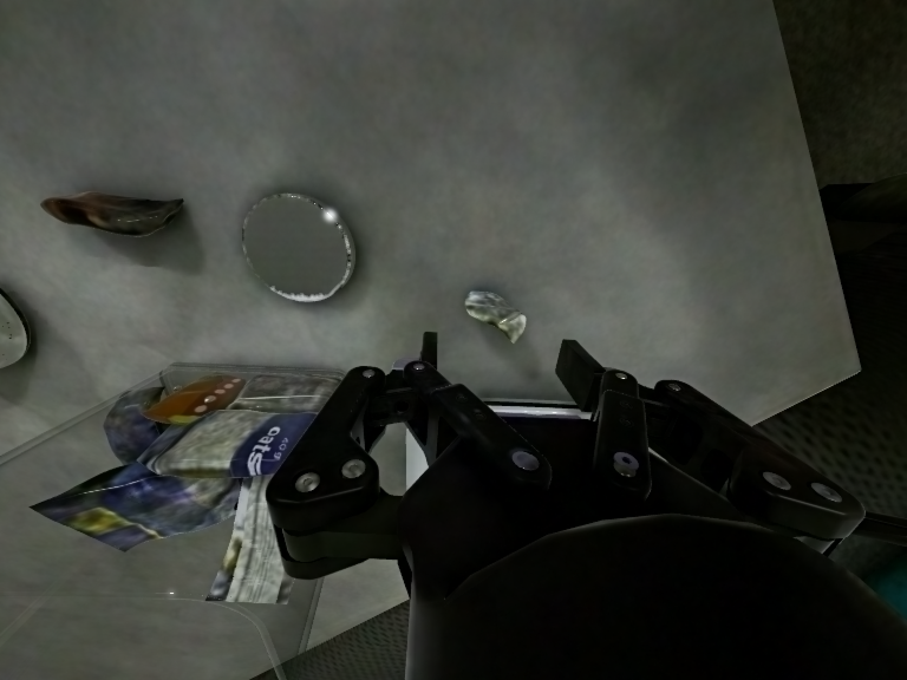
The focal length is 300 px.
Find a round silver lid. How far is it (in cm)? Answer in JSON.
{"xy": [286, 259], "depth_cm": 18.3}
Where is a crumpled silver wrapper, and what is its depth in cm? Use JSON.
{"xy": [509, 320], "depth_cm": 17.5}
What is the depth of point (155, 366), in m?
0.225
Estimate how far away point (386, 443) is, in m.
0.265
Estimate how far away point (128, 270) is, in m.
0.195
